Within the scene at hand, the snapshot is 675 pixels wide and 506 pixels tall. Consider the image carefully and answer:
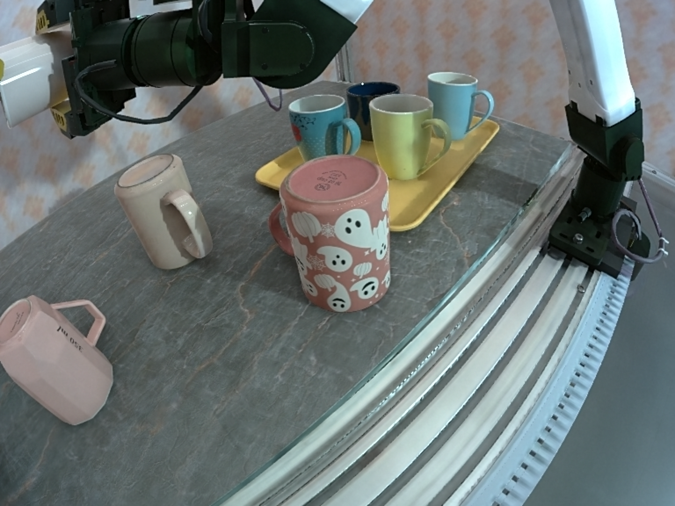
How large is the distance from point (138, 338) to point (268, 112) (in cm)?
61.3

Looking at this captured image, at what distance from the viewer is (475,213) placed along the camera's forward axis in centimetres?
40.0

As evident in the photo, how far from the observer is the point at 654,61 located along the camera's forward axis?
1.191 ft

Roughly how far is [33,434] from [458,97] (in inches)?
27.75

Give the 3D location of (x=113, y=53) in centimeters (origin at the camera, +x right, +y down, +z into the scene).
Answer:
(-15.7, -14.0, 17.9)

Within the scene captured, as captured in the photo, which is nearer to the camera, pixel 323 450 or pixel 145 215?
pixel 323 450

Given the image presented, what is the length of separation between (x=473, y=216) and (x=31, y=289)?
25.56 inches

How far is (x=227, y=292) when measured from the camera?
348mm

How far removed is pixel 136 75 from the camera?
189 millimetres

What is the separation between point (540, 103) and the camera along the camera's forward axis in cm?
60.6

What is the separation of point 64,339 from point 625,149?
1.788ft

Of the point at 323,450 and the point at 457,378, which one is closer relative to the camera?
the point at 323,450

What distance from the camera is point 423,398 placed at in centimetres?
25.5

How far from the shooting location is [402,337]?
288 mm

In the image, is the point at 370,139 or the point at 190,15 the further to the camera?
the point at 370,139

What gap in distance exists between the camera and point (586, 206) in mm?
338

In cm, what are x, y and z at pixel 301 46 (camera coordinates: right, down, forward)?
(-2.0, -11.8, 17.3)
